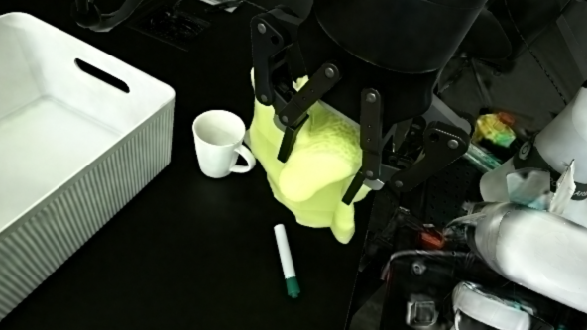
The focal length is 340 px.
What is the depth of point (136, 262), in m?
0.499
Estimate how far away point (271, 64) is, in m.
0.209
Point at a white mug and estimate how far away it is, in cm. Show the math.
Location: (209, 133)
Edges: (215, 110), (230, 173)
Apparent span = √((230 − 215)² + (173 − 110)²) = 65 px
True span ≈ 11.9 cm
Distance from the camera = focal length × true span ÷ apparent span = 340 × 11.9 ÷ 65 = 62.2 cm
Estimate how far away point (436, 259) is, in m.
0.590
